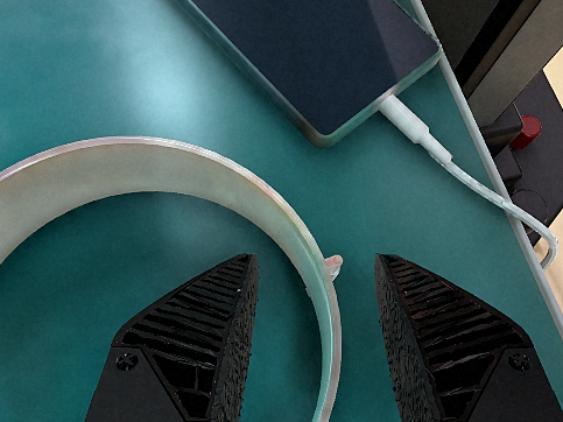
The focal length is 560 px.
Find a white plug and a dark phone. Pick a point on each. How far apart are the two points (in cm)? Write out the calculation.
White plug: at (405, 114), depth ≈ 22.6 cm
Dark phone: at (353, 60), depth ≈ 23.1 cm
Gap in the image plane ≈ 3.1 cm
Depth gap = 23.1 - 22.6 = 0.5 cm
Straight-line distance = √(gap in the image plane² + depth gap²) = √(3.1² + 0.5²) = 3.1 cm
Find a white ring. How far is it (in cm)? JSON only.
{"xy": [152, 161], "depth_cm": 18.0}
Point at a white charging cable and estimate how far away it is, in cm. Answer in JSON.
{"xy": [461, 174], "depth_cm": 22.6}
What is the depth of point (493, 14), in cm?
47.1
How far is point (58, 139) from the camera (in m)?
0.214
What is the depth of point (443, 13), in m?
0.540
